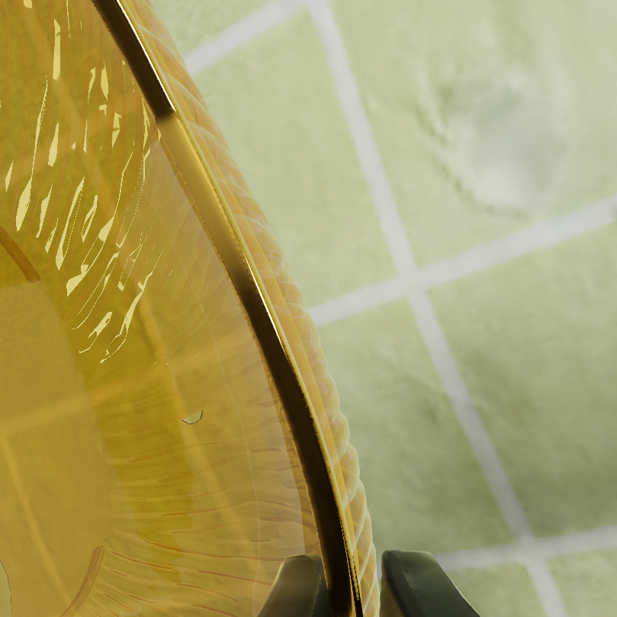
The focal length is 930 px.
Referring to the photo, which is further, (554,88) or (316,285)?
(316,285)

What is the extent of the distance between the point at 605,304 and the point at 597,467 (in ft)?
0.071

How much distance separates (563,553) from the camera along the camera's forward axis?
121 mm

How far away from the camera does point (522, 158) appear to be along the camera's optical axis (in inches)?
4.23

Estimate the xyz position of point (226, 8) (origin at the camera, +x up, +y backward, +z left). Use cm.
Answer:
(4.1, -12.7, 1.1)

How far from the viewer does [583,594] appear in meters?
0.122

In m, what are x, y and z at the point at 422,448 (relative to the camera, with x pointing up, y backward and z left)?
(-0.019, -0.125, -0.015)

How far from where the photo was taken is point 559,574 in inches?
4.82

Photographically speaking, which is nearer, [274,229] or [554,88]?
[554,88]

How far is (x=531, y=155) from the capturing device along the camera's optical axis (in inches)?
4.21

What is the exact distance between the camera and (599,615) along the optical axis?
0.122 m

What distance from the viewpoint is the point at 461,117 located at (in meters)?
0.111

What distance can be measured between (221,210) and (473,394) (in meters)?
0.048

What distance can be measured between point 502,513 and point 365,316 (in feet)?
0.105

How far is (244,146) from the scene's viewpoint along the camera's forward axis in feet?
0.427

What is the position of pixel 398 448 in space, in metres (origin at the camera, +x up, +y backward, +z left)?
(-0.019, -0.127, -0.012)

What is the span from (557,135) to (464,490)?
0.048 metres

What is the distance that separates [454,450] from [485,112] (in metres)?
0.044

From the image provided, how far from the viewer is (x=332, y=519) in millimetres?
85

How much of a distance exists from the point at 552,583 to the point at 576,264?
0.045 metres
